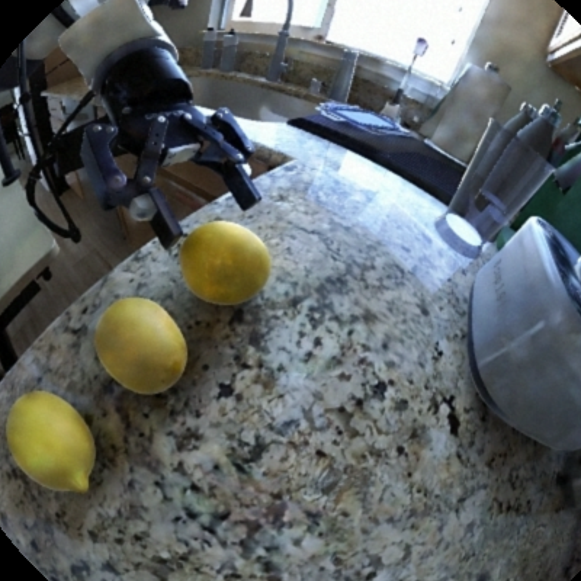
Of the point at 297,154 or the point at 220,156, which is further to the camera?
the point at 297,154

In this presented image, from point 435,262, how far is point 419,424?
202 millimetres

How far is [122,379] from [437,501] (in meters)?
0.232

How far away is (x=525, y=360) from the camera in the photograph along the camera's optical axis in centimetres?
13.1

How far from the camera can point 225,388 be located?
0.169 m

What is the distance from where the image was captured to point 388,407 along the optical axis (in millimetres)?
178

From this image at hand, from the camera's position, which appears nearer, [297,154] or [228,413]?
[228,413]

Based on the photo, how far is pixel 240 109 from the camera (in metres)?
0.906

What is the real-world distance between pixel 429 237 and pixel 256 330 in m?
0.268

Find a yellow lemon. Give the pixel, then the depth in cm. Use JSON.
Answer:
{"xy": [127, 328], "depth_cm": 12.3}

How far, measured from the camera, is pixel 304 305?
0.221 m

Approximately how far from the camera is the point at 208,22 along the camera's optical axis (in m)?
0.769

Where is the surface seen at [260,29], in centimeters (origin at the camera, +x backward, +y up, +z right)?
(-75.2, 112.9, -15.7)

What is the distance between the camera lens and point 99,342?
123mm

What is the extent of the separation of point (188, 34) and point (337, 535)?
1769 mm

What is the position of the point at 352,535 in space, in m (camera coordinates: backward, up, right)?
(-0.117, -0.160, 0.037)

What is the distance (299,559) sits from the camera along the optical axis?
0.104m

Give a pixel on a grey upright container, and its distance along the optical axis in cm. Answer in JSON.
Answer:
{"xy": [339, 90], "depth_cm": 70.2}

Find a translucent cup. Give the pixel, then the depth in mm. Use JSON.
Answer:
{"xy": [471, 224], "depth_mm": 284}

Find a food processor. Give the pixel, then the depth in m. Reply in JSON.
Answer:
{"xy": [535, 368], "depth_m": 0.123}

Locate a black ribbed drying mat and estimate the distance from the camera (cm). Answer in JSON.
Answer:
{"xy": [419, 172], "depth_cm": 42.1}

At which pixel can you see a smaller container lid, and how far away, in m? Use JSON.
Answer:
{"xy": [339, 115], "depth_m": 0.517}

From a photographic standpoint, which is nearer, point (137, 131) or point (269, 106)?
point (137, 131)
